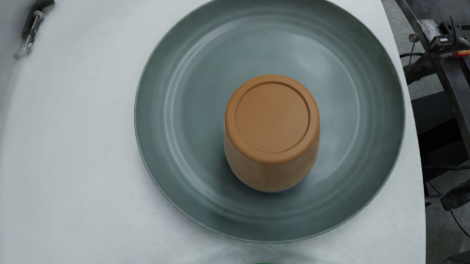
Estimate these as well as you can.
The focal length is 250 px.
A gripper closing on the orange cup near [256, 127] needs an opening of about 5.1 cm.
Seen from the camera, the orange cup near [256, 127] lies at a depth of 12.9 cm.
